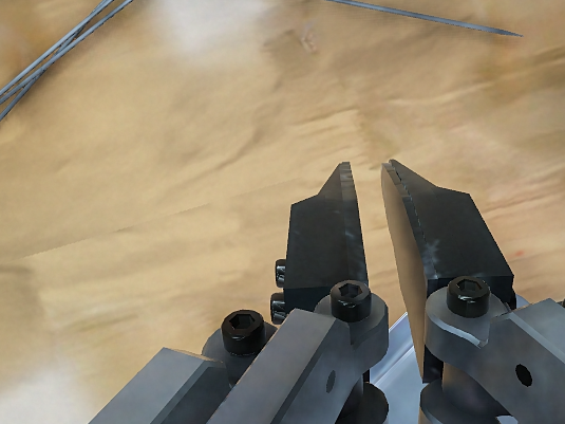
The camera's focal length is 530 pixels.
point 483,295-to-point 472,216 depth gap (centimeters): 2.6
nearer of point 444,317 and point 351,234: point 444,317
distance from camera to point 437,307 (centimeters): 6.7
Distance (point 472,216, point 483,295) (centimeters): 2.9
